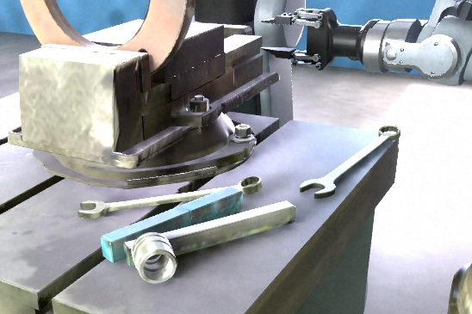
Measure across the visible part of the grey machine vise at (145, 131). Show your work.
True size ≈ 16.3 cm
Edge pixels: (137, 52), (152, 186)
Apparent size = √((152 - 137)² + (186 - 52)²) = 135 px
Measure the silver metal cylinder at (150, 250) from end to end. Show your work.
True size ≈ 5.0 cm
Edge pixels: (142, 234), (165, 281)
Apparent size = √((165 - 142)² + (281 - 234)²) = 52 px
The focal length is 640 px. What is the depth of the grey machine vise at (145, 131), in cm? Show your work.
Distance = focal length · true size / apparent size = 640 · 16.3 / 135 = 77.3 cm
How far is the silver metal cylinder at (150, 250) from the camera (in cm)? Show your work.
Distance = focal length · true size / apparent size = 640 · 5.0 / 52 = 61.5 cm
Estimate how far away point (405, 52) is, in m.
0.89
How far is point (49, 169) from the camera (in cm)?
85.9
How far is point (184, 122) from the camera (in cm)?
83.4
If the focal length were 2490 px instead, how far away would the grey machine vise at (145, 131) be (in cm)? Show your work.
Distance = focal length · true size / apparent size = 2490 · 16.3 / 135 = 300.6 cm
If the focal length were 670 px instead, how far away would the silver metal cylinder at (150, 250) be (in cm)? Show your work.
Distance = focal length · true size / apparent size = 670 · 5.0 / 52 = 64.4 cm
